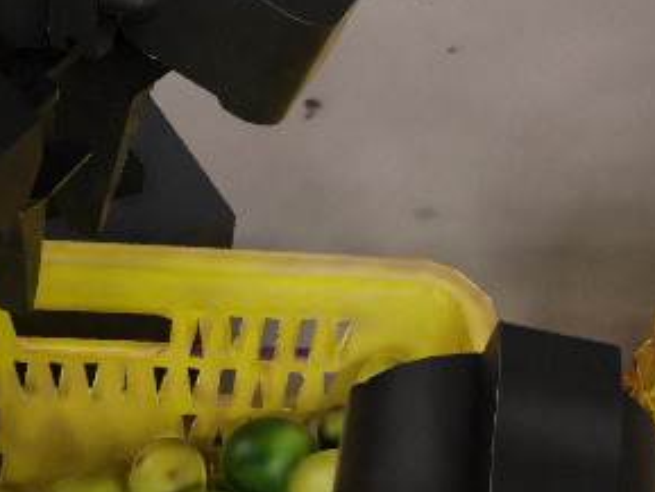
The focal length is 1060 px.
[INFO] pixel column 502, row 125 range from camera (centimetres): 99.3
[INFO] additional distance pixel column 372, row 55 beyond pixel column 211, row 200 (centimetres): 44.1
[INFO] line length pixel column 468, row 180 to pixel column 633, row 89 (centimetres): 24.0
[INFO] depth of pixel column 268, row 116 (centimetres): 25.0
[INFO] viewer distance to pixel column 468, row 180 (centimetres): 93.3
